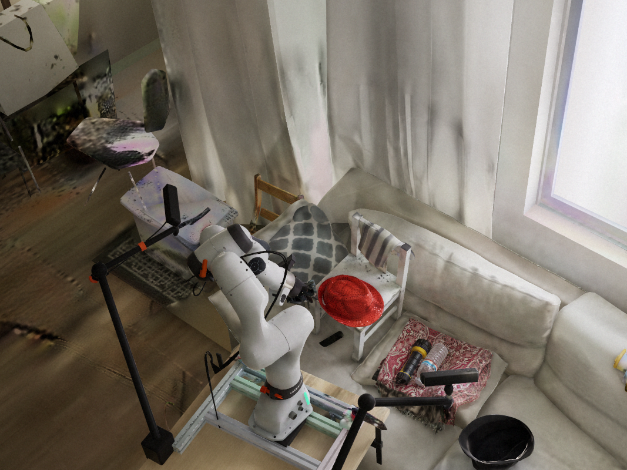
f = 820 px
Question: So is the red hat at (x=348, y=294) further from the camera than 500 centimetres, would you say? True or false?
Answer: false

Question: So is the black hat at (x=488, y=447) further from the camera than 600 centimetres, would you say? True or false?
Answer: false

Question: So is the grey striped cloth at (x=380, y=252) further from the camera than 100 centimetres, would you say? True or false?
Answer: true

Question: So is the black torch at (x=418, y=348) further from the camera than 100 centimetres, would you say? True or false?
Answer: true

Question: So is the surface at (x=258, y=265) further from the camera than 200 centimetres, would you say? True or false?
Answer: true

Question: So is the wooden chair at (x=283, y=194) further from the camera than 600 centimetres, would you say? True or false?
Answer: false

